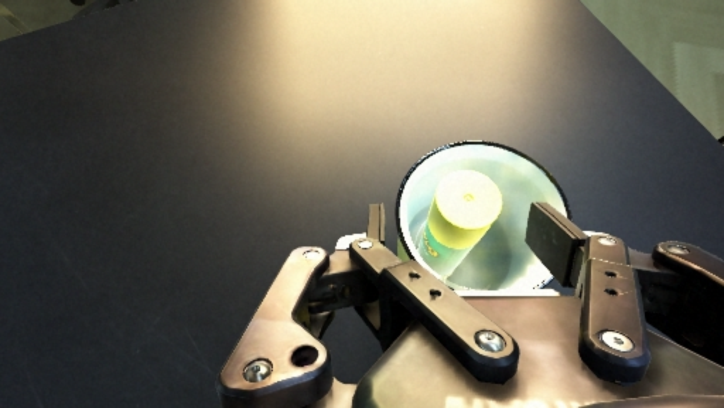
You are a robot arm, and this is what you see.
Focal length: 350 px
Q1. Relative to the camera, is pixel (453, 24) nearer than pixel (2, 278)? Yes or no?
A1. No

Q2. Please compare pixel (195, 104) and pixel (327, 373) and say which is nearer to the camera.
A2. That's pixel (327, 373).

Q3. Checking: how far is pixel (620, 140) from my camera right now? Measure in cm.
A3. Estimated at 30.4 cm.

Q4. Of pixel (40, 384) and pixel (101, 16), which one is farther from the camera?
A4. Pixel (101, 16) is further away.

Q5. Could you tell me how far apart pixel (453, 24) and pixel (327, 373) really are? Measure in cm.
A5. ~38.6 cm

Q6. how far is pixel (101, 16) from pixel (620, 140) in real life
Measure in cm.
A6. I'd say 56.2 cm.

